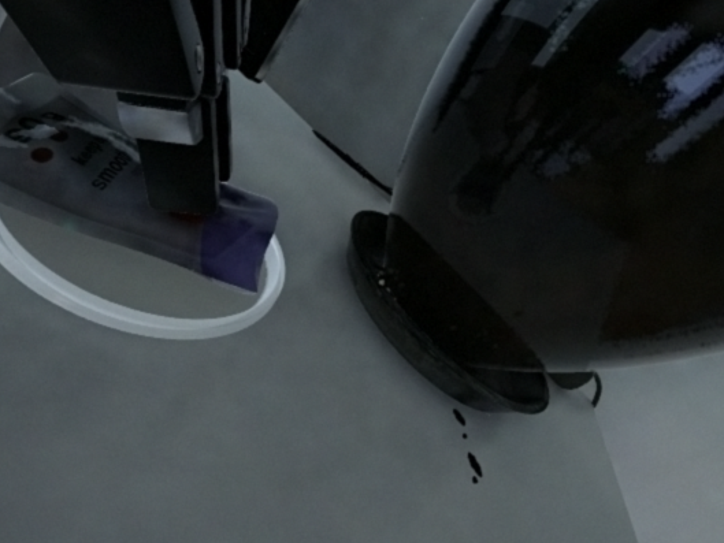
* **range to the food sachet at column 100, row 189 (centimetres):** 11
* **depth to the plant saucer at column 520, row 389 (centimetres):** 26
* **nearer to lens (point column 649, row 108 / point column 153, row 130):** point column 153, row 130
